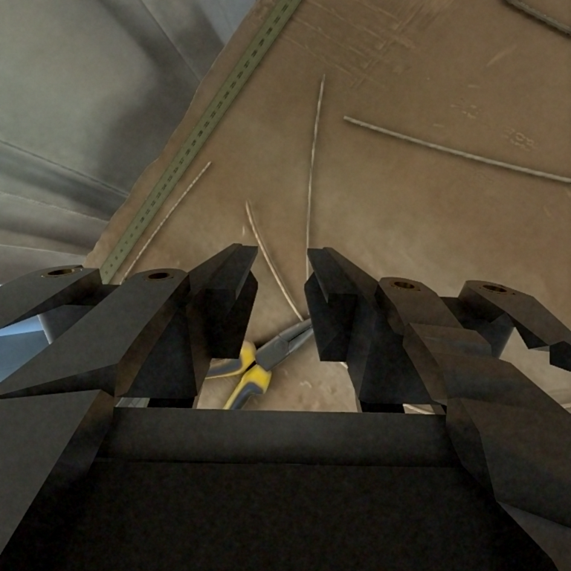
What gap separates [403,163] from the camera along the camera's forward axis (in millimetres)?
163

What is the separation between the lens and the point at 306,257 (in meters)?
0.179

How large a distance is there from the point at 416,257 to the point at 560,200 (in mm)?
89

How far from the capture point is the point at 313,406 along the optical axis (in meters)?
0.182

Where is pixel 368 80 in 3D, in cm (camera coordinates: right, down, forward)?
(6.3, -15.6, 16.9)

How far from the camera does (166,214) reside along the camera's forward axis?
0.710ft

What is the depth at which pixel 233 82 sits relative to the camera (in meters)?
0.195

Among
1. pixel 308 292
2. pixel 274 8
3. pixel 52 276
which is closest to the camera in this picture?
pixel 52 276

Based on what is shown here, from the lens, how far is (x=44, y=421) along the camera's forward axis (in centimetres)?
1.6

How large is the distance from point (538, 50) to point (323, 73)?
0.453 ft

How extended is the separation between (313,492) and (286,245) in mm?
176

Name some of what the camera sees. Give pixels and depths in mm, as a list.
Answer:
- thin off-white stick (398,135): 161 mm
- long thin stick (554,22): 138 mm
- green measuring tape (127,243): 226 mm

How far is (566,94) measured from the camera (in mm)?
139

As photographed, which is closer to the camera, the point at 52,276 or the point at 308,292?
the point at 52,276

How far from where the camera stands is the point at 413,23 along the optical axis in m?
0.161

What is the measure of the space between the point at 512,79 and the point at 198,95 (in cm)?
24.3

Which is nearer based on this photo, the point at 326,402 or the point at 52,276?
the point at 52,276

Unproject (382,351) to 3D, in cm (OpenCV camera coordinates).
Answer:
(2.1, 1.4, 4.7)
